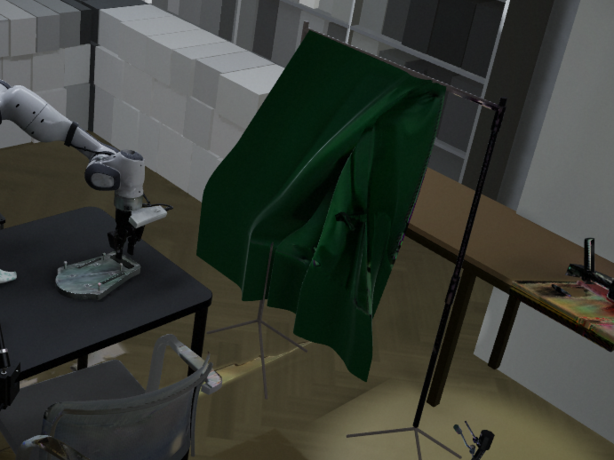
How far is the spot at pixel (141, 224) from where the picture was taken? Roughly 2.73 m from the viewpoint.
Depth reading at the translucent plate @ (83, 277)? Its depth is about 2.75 m.
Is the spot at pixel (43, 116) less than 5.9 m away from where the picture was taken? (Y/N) Y.
